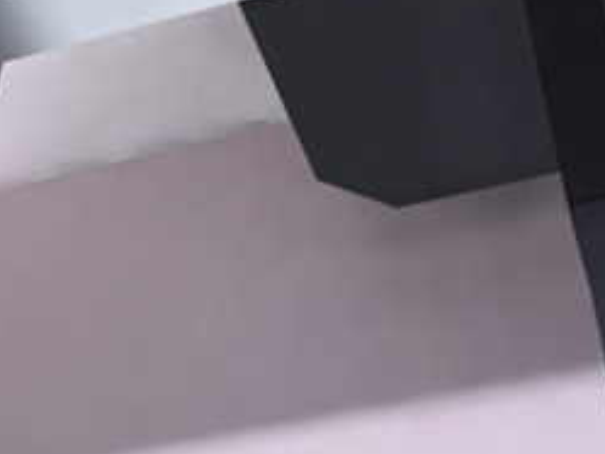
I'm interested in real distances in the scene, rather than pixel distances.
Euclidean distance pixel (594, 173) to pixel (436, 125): 0.4 metres.
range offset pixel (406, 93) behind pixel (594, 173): 0.4 metres.
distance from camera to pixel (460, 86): 1.2 metres.
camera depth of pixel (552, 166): 1.3 metres.
